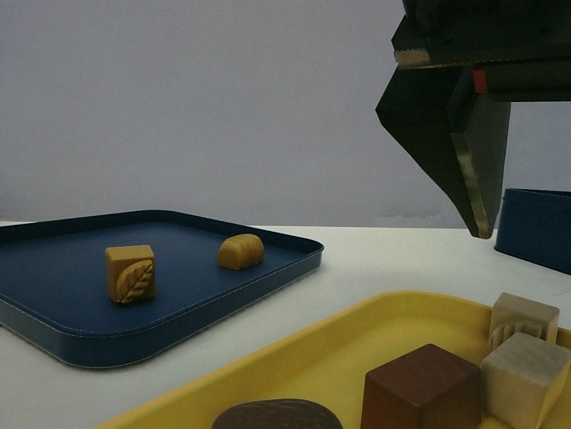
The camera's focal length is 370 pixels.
<question>Work out how far the spot at (407, 326) is from the camera's viewpoint. Use a full sentence.</question>
<answer>From where the picture was taken, the spot at (407, 326) is about 176mm away.</answer>
<question>Farther one, the brown chocolate at (139, 279) or the spot at (124, 133)? Use a full sentence.</question>
<answer>Seen from the camera, of the brown chocolate at (139, 279) and the spot at (124, 133) the further one is the spot at (124, 133).</answer>
<question>distance from camera to the spot at (285, 227)? Use a full sentence.</question>
<answer>The spot at (285, 227) has a depth from the camera of 395mm.</answer>
<question>i need the depth for the spot at (380, 375)
Use a full sentence.</question>
<answer>Looking through the camera, the spot at (380, 375) is about 104mm away.</answer>
<question>Measured from the camera, is the spot at (87, 299) farther than the spot at (384, 224)?</question>
<answer>No.</answer>
